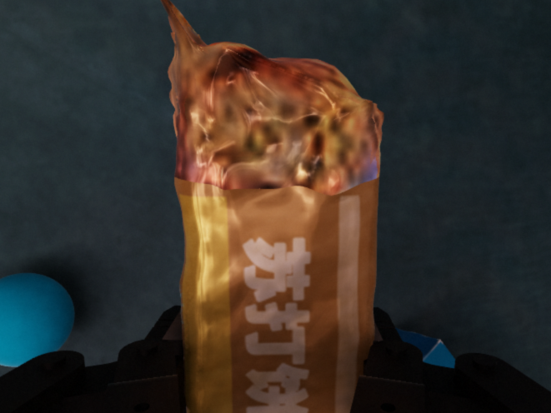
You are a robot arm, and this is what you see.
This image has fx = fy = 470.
point-to-point distance the yellow cookie pack at <268, 121>–the small blue ball at <12, 320>: 207 millimetres
closest between the spot at <250, 359> and the small blue ball at <12, 320>: the spot at <250, 359>
the yellow cookie pack at <268, 121> distance from lens: 101 millimetres
Distance (the spot at <278, 248>, the spot at <267, 153>): 21 millimetres
